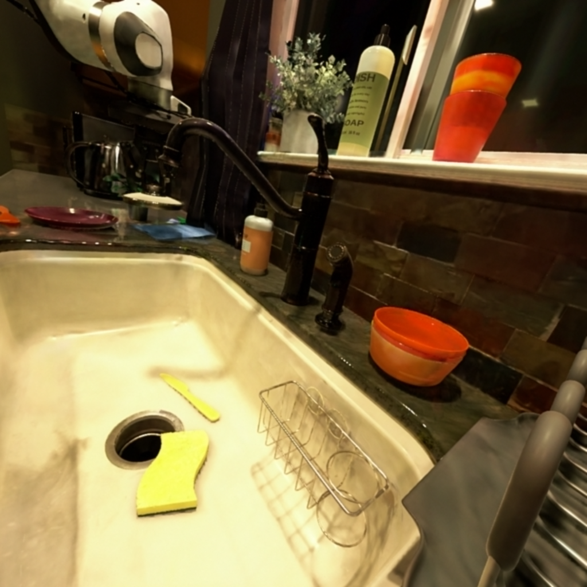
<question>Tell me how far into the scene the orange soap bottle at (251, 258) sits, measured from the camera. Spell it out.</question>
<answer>Six hundred one millimetres.</answer>
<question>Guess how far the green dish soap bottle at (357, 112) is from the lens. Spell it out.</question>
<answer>Four hundred eighty-six millimetres.</answer>
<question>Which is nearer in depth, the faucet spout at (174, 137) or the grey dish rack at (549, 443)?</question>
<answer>The grey dish rack.</answer>
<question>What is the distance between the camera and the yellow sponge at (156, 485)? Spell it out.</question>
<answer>Three hundred fifty-eight millimetres.</answer>
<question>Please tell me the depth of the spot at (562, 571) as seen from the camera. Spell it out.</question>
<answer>One hundred fifty-six millimetres.</answer>
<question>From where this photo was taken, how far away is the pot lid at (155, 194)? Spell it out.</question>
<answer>Six hundred ninety-two millimetres.</answer>
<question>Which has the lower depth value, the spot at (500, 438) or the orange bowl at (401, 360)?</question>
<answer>The spot at (500, 438).</answer>
